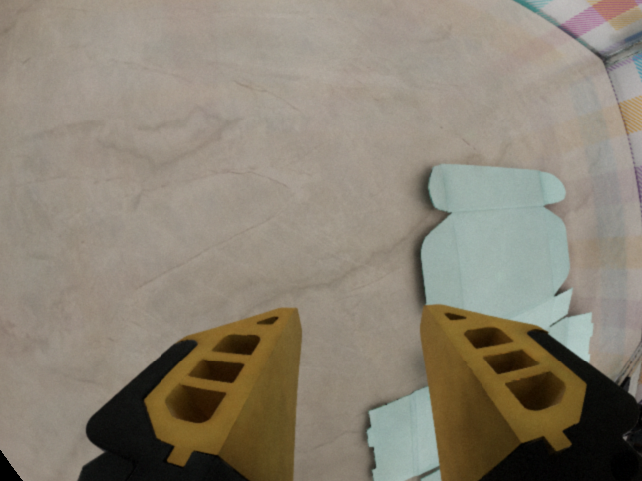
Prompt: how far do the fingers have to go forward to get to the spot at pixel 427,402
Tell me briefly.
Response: Around 0.048 m forward.

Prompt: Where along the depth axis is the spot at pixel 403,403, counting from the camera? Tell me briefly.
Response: Somewhere near 0.200 m.

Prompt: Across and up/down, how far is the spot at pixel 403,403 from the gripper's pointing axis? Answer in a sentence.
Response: You'd move 0.033 m right and 0.150 m down.

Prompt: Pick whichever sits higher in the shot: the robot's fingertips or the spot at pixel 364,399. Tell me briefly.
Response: In the shot, the robot's fingertips appear higher than the spot at pixel 364,399.

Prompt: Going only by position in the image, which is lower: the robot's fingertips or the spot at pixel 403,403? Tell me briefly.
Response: In the image, the spot at pixel 403,403 appears lower than the robot's fingertips.

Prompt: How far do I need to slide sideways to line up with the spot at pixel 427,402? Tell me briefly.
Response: For the spot at pixel 427,402: 0.054 m right.

